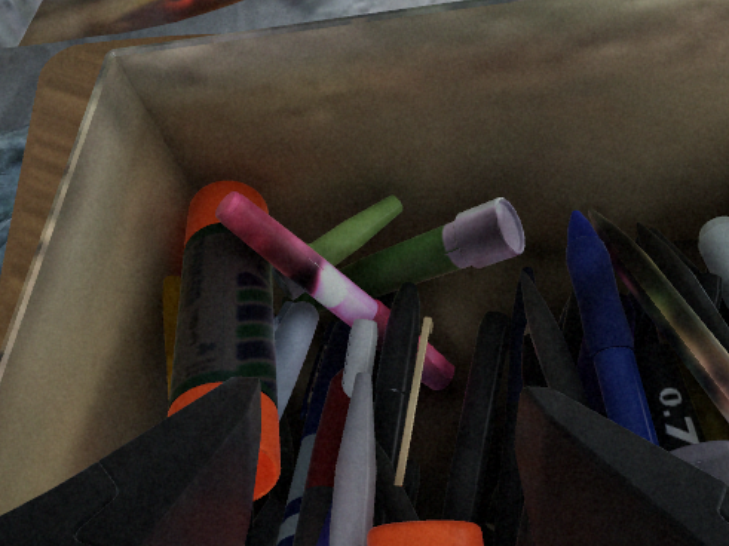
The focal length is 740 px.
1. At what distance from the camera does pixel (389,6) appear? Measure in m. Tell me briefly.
Pixel (389,6) appears at a camera distance of 1.142 metres.
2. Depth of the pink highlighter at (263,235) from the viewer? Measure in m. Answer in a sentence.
Measured from the camera, the pink highlighter at (263,235) is 0.196 metres away.
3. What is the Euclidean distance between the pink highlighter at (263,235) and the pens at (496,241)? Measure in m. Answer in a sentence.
In the real scene, the pink highlighter at (263,235) and the pens at (496,241) are separated by 0.063 metres, point to point.
